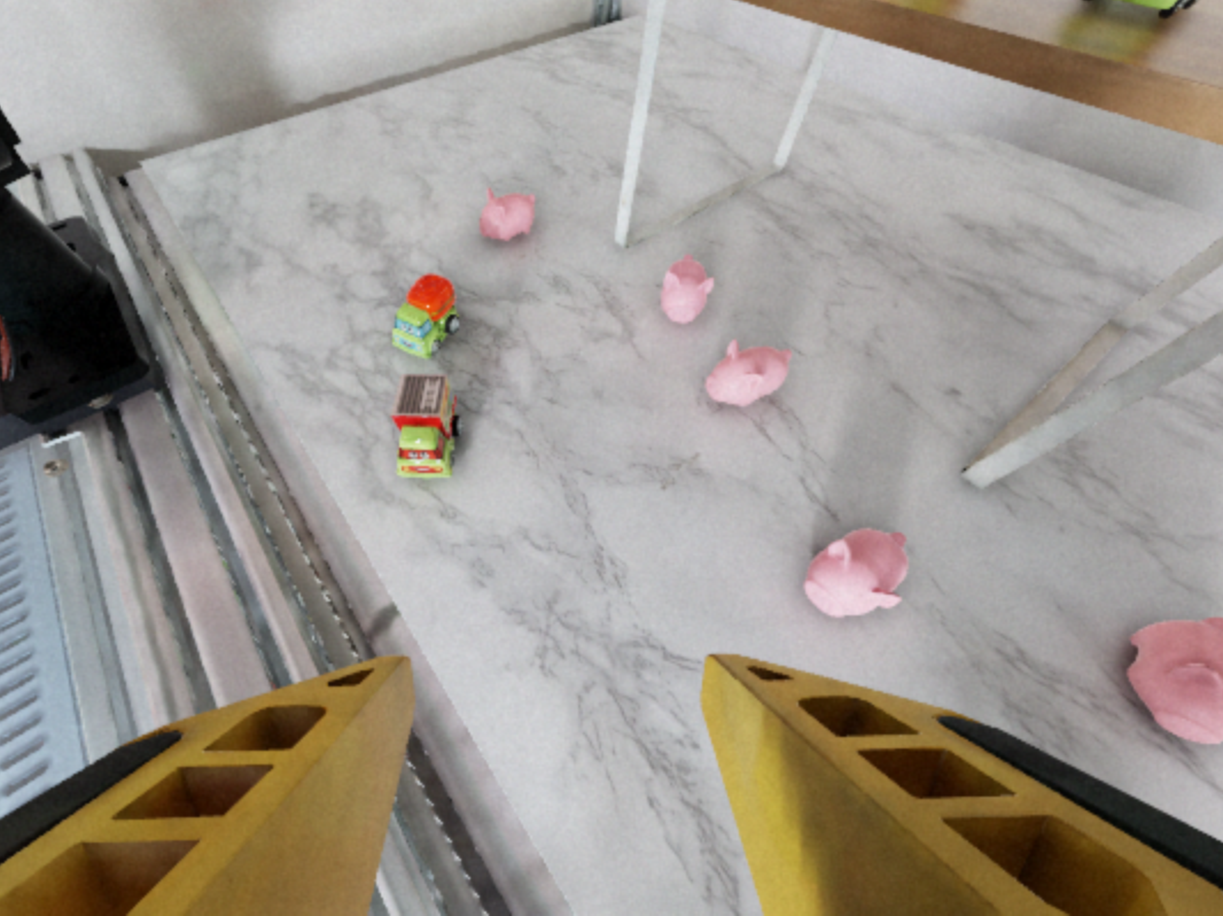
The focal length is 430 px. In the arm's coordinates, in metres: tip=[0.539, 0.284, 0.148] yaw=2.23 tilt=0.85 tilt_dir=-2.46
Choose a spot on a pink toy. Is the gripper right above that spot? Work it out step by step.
Pink toy: at (1208, 692)
Where the gripper would land: (558, 698)
Gap right in the picture ≈ 0.254 m
Gap up in the picture ≈ -0.004 m
Picture right, in the arm's axes = (cos(yaw), sin(yaw)) = (cos(2.23), sin(2.23)) = (-0.612, 0.790)
Picture up, in the arm's axes = (-sin(yaw), cos(yaw)) = (-0.790, -0.612)
Move = gap right × picture right + gap up × picture up = 0.254 × (-0.612, 0.790) + (-0.004) × (-0.790, -0.612) = (-0.152, 0.203) m
Target = tip + move = (0.539, 0.284) + (-0.152, 0.203) = (0.387, 0.487) m
Distance to move = √((-0.152)² + 0.203²) = 0.254 m
Lined up (within 0.02 m)? 0.254 ≥ 0.02, so no
